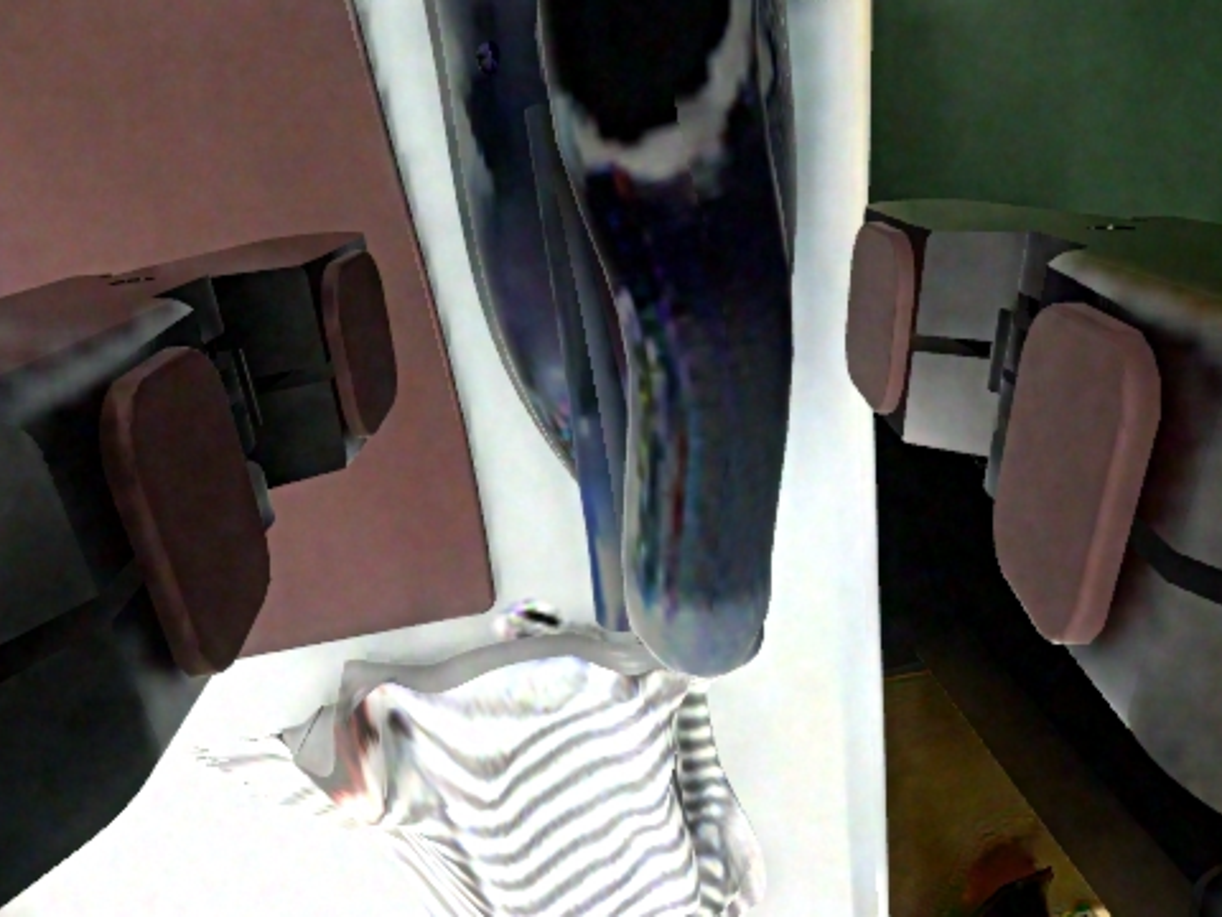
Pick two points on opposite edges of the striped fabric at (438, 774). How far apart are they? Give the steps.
Real size ≈ 22.1 cm
Endpoints: (211, 774), (724, 774)
Size in pixels = 724 - 211 = 513 px
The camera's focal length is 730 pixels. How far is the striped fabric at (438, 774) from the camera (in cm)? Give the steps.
Depth = focal length · real size / size in pixels = 730 · 22.1 / 513 = 31.4 cm
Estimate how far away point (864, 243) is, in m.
0.13
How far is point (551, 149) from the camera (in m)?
0.15
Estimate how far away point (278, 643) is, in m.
0.27
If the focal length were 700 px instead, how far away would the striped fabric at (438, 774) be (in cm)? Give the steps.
Depth = focal length · real size / size in pixels = 700 · 22.1 / 513 = 30.2 cm
